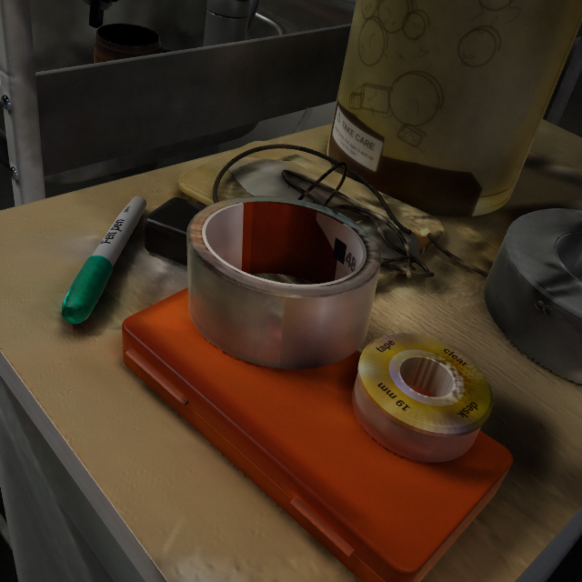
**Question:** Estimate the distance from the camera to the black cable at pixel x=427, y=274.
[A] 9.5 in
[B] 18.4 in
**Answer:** B

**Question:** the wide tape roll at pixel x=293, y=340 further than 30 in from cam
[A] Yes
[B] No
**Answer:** B

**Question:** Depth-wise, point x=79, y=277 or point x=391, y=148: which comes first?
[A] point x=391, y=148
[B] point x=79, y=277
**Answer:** B

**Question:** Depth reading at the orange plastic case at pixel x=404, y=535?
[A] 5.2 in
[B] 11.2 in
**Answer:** B

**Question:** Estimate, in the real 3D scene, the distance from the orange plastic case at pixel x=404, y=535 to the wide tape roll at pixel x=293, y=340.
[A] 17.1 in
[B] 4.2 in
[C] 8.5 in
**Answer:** B

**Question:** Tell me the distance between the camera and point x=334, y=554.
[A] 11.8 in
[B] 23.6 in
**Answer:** A

